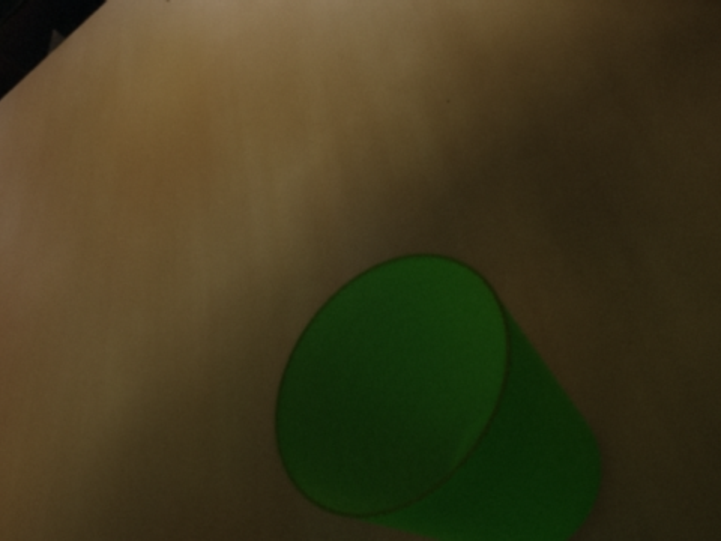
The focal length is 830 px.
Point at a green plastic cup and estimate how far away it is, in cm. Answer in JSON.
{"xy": [364, 426], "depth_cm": 26.9}
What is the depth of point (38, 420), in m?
0.502
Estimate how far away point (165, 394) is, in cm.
43.0
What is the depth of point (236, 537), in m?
0.348
